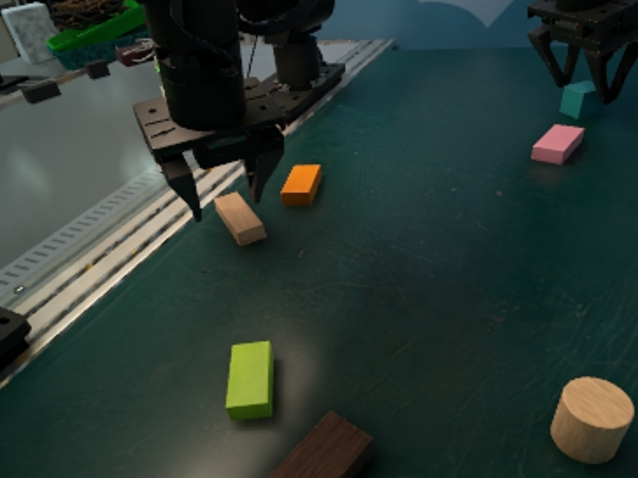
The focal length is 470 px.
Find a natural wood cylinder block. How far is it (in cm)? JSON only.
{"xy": [589, 407], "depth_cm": 21.7}
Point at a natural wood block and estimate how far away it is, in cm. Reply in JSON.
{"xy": [235, 207], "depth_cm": 44.0}
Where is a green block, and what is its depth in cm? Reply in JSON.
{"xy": [258, 391], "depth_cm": 27.1}
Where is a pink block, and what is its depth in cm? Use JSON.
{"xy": [544, 151], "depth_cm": 45.4}
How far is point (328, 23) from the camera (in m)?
0.94
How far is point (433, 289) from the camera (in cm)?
33.9
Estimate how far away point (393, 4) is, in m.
0.86
